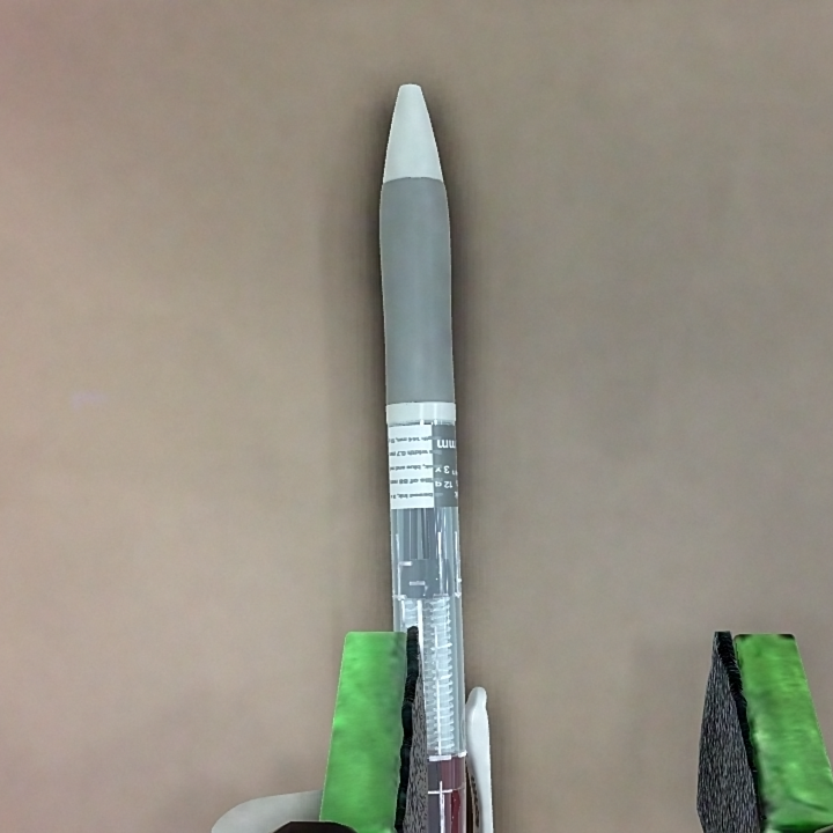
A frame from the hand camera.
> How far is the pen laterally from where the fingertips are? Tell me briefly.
18 mm left to line up with the pen.
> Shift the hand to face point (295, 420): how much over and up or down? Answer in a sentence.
I'd say 41 mm left and 10 mm up.
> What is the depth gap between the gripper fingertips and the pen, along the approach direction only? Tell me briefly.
51 mm ahead.
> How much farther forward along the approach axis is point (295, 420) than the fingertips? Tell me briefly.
64 mm.
